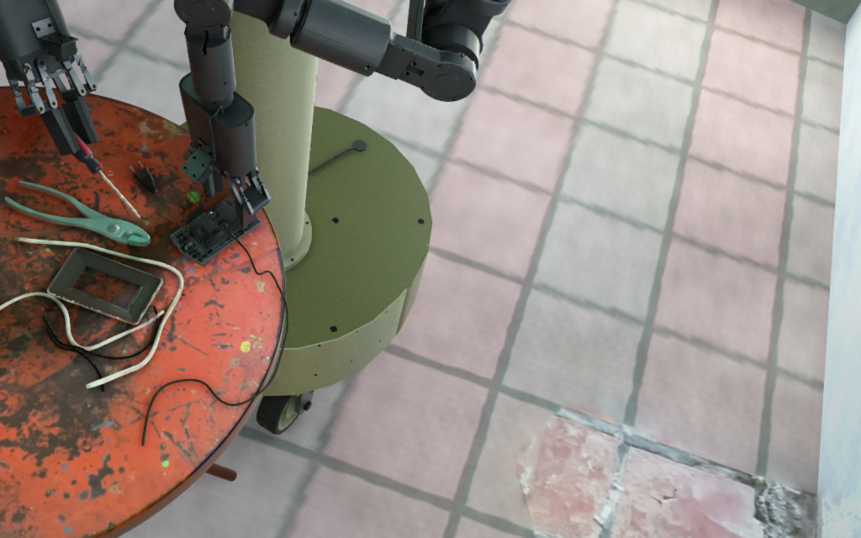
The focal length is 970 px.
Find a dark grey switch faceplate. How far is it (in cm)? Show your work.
Position in the image: (113, 269)
Edges: (59, 269), (150, 302)
Apparent span = sqrt((150 - 59)^2 + (302 - 269)^2) = 97 px
Real span: about 12.1 cm
Depth = focal length * real span / apparent span = 970 * 12.1 / 97 = 121.0 cm
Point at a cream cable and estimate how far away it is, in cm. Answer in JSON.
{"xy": [171, 307], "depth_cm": 120.2}
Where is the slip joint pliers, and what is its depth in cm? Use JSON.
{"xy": [100, 225], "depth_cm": 124.4}
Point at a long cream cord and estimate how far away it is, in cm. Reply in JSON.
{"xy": [76, 344], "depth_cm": 115.0}
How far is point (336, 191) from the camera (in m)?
1.850
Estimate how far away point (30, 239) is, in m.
1.225
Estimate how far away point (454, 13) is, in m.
1.083
